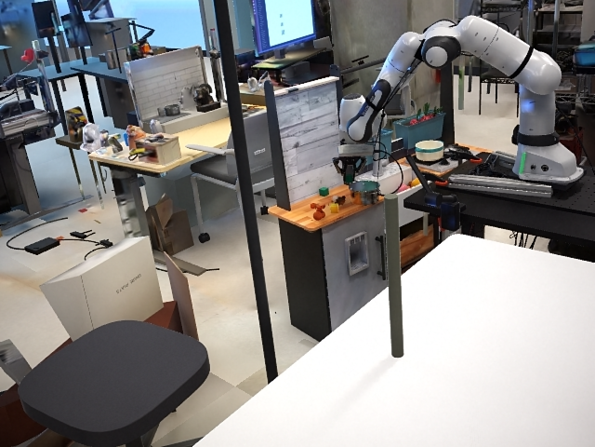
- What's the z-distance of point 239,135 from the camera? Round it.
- 1.3 m
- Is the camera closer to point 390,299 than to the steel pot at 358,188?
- yes
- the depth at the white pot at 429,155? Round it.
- 2.9 m
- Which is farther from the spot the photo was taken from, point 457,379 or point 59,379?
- point 59,379
